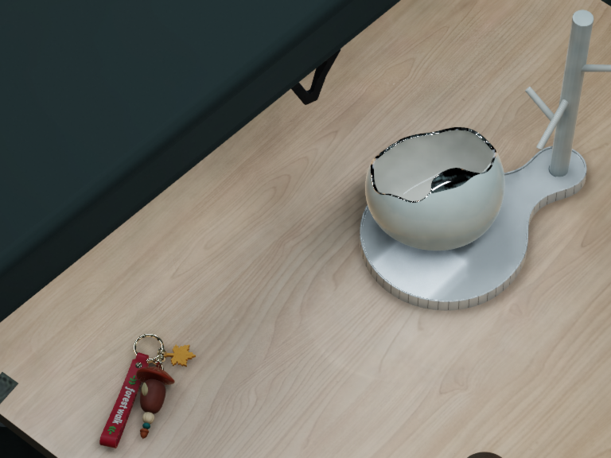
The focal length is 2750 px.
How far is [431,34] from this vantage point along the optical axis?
2.921m

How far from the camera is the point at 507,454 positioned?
2614 millimetres

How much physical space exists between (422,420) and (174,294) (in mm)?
284

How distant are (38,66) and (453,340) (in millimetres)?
1702

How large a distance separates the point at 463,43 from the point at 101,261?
46.7 centimetres

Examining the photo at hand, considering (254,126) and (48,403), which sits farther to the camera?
(254,126)

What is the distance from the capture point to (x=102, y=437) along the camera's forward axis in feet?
8.562

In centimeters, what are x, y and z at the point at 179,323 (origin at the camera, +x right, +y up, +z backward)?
(-12.4, -9.3, -270.4)

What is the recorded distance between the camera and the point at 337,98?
2.871m

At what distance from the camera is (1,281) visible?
967 millimetres

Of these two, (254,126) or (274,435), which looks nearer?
(274,435)

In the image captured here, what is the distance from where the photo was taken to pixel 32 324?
8.871 feet

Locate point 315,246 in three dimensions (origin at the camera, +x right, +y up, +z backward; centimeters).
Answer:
(1.0, -1.8, -275.8)

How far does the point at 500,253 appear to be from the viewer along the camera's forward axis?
2.736 metres

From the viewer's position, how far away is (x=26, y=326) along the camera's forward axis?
270.2cm

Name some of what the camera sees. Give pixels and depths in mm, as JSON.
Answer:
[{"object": "red strap keychain", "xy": [110, 433], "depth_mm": 2612}, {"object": "white bowl", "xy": [465, 172], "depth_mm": 2666}, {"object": "white stand", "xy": [489, 260], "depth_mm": 2731}]

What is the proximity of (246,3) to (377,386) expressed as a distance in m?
1.647
